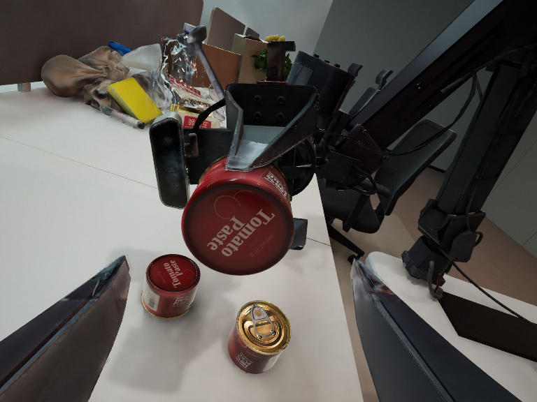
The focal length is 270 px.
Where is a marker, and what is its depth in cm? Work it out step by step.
Pixel: (131, 121)
Opposite edges: (102, 107), (145, 126)
Span in pixels = √((145 − 102)² + (126 − 107)²) = 47 px
Actual span ≈ 10.6 cm
Depth = focal length × actual span ÷ span in pixels = 270 × 10.6 ÷ 47 = 60.9 cm
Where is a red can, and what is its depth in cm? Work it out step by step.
Pixel: (251, 238)
Opposite edges: (185, 206), (294, 226)
Span in pixels = √((294 − 185)² + (226 − 206)²) = 111 px
Actual span ≈ 4.9 cm
Depth = focal length × actual span ÷ span in pixels = 270 × 4.9 ÷ 111 = 11.9 cm
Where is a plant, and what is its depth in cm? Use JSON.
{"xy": [262, 55], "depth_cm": 127.4}
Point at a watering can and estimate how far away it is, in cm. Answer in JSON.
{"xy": [197, 37], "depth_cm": 66.9}
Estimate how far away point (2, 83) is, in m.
0.528
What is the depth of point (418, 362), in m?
0.067
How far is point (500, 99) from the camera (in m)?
0.318
